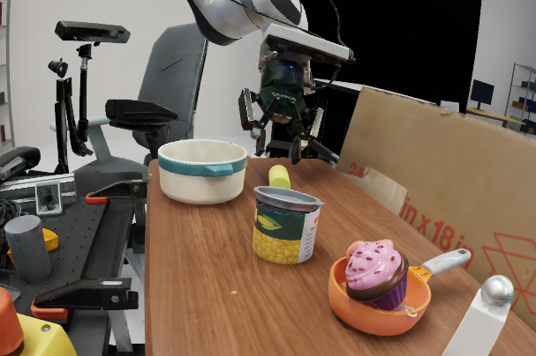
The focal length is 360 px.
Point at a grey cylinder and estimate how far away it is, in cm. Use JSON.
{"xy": [36, 263], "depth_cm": 32.8}
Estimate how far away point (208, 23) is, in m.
0.559
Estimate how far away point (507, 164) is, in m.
0.347
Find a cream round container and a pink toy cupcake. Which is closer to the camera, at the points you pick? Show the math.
Cream round container: at (212, 159), depth: about 55.1 cm
Pink toy cupcake: at (375, 266), depth: about 23.5 cm
Comparison: 23.5 < 55.1
Closer: pink toy cupcake
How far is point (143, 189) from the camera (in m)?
0.528
